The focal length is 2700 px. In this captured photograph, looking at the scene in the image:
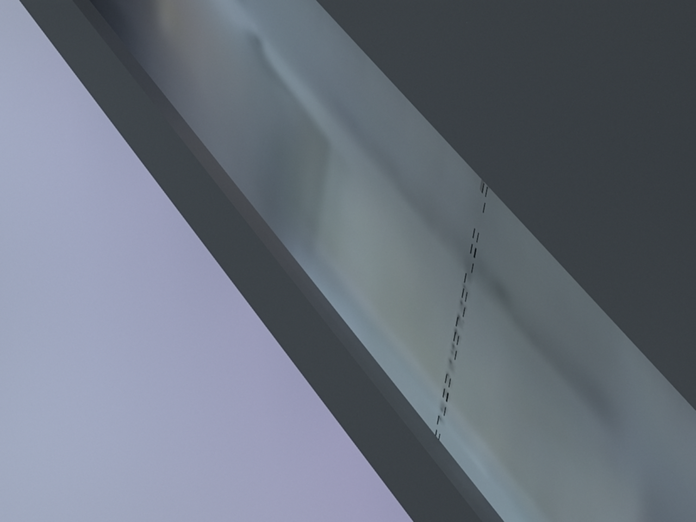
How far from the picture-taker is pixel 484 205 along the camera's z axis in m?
3.66

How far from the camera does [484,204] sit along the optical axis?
365.9 centimetres

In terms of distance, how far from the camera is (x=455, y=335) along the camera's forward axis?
149.24 inches

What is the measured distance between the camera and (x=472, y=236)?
3.70m

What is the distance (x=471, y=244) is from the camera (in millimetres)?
3709

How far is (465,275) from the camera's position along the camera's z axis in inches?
147.15

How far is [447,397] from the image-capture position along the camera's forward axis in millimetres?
3839

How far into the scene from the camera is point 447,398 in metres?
3.84
